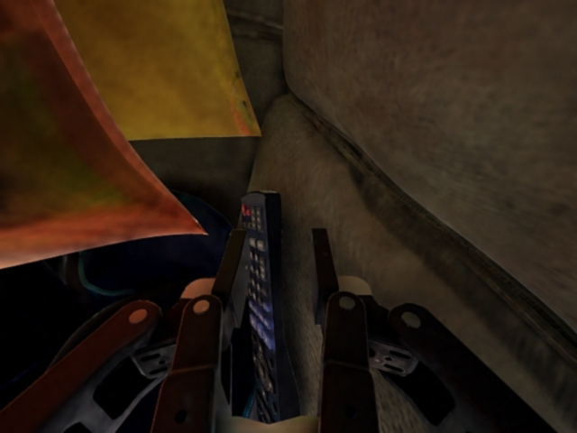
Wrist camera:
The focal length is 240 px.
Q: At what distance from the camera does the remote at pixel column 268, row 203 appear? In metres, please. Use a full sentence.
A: The distance between the lens and the remote at pixel column 268, row 203 is 0.130 meters.
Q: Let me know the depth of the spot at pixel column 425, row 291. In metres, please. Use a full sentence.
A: The distance from the camera to the spot at pixel column 425, row 291 is 0.112 meters.
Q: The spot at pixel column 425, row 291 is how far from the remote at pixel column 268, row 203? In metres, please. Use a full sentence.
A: A straight line from the remote at pixel column 268, row 203 to the spot at pixel column 425, row 291 would be 0.087 meters long.
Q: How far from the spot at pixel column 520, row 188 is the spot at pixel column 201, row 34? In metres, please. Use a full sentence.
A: The spot at pixel column 201, row 34 and the spot at pixel column 520, row 188 sit about 0.141 meters from each other.
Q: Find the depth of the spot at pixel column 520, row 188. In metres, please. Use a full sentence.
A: The spot at pixel column 520, row 188 appears at a camera distance of 0.061 meters.
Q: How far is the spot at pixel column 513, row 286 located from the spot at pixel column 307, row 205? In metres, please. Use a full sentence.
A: The distance from the spot at pixel column 513, row 286 to the spot at pixel column 307, row 205 is 0.105 meters.
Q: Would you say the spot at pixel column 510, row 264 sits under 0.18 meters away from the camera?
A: yes
